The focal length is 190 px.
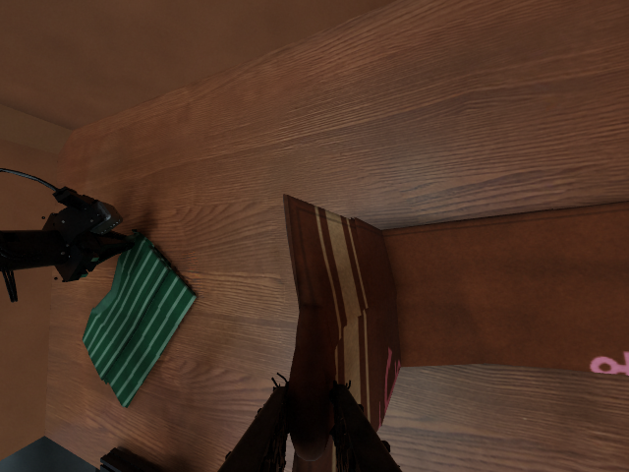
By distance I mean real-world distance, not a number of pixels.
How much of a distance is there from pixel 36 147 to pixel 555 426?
111.3 cm

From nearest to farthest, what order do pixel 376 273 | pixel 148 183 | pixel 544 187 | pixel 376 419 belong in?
pixel 376 419
pixel 376 273
pixel 544 187
pixel 148 183

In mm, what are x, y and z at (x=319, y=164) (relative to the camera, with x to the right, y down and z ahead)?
(8, -106, 288)

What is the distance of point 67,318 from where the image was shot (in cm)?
49.9

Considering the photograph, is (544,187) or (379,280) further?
(544,187)

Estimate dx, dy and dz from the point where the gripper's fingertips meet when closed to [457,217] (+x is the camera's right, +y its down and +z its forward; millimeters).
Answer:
(170, -78, 152)

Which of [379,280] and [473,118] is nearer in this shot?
[379,280]

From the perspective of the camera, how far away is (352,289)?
0.131 m

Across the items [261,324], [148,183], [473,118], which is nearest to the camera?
[473,118]

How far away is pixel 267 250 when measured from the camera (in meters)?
0.312

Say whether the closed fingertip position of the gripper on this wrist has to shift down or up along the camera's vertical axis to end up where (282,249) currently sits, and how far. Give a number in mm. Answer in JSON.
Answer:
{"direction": "up", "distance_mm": 35}

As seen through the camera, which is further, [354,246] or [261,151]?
[261,151]

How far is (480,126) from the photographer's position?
225 mm

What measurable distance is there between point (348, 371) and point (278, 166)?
286 millimetres

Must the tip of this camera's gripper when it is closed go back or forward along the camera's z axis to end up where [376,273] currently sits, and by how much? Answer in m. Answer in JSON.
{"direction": "forward", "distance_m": 0.098}

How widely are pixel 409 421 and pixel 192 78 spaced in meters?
0.651

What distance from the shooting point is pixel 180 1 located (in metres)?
0.258

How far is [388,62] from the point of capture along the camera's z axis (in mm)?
262

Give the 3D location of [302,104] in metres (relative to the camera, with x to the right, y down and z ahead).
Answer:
(-0.019, -0.204, 0.302)

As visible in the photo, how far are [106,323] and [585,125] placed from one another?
0.832 meters

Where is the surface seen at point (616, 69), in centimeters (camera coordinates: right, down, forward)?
(29.6, -16.3, 19.0)

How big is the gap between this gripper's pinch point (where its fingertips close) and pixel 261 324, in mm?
261

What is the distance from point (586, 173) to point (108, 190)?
2.656 feet

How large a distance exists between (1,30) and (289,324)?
612 mm

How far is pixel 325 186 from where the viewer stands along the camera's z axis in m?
0.284

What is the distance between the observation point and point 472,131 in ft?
0.746

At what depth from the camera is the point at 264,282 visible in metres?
0.311
